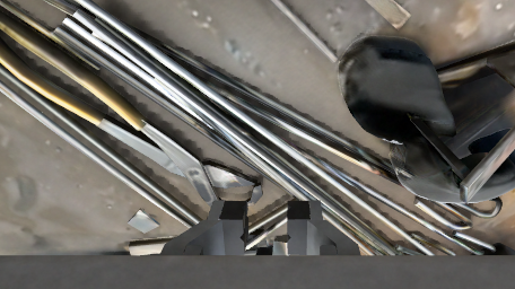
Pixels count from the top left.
Let me know if the long thin metal rod at (x=253, y=155) or the yellow handled pliers at (x=164, y=152) is nearer to the fingertips. Closest is the long thin metal rod.
Is point (x=342, y=151) still farther away than 20 centimetres along the line the tool tip is pointing? no
How far is point (x=411, y=58) from my fingertips? My estimate: 14 centimetres.
From the jaws, how far left or right is point (x=342, y=151)? It's 5 centimetres to the right.
